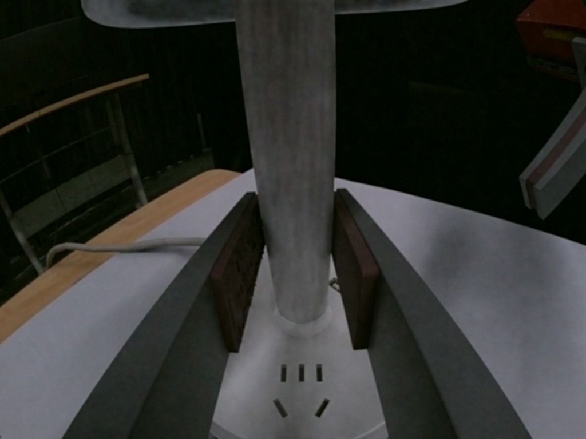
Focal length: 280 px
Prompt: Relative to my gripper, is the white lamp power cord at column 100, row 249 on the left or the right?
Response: Left

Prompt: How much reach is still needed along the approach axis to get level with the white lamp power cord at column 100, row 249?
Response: Approx. 8.8 centimetres

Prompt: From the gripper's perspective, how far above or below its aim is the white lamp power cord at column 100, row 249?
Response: 6.2 centimetres down

